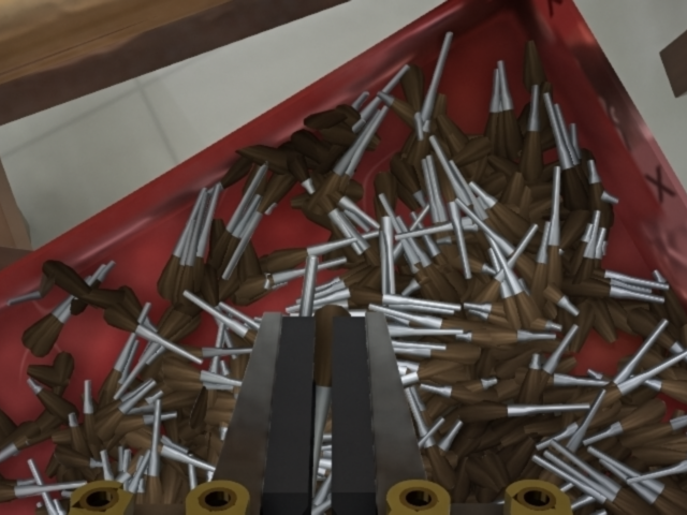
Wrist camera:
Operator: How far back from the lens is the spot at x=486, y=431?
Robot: 38.2 cm
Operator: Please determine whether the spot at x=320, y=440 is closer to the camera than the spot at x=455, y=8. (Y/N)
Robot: Y
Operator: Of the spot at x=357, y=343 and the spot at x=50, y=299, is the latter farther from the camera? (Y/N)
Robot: Y
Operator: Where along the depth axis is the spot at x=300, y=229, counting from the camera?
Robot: 40.3 cm
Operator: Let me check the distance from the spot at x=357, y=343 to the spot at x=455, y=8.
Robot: 18.8 cm
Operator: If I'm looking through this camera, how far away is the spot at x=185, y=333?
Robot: 39.8 cm
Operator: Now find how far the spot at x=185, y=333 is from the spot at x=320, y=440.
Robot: 17.7 cm
